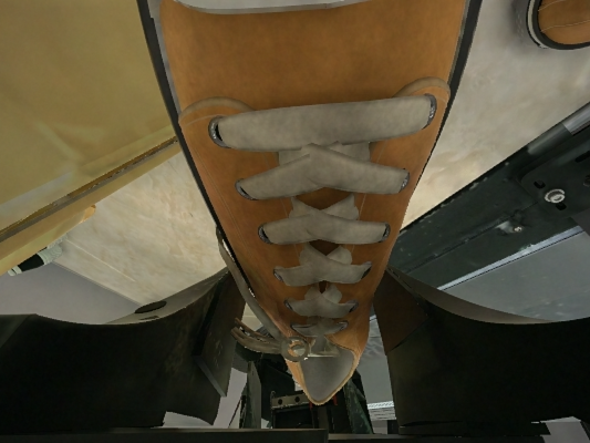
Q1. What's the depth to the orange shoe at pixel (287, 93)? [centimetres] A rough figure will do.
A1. 5 centimetres

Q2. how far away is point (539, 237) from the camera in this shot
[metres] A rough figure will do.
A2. 0.24 metres

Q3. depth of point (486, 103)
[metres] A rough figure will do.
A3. 0.19 metres

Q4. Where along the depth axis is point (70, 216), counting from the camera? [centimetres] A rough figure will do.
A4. 13 centimetres

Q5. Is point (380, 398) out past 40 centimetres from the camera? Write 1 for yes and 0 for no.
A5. 1

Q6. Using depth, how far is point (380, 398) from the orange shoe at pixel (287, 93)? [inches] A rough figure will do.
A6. 35 inches

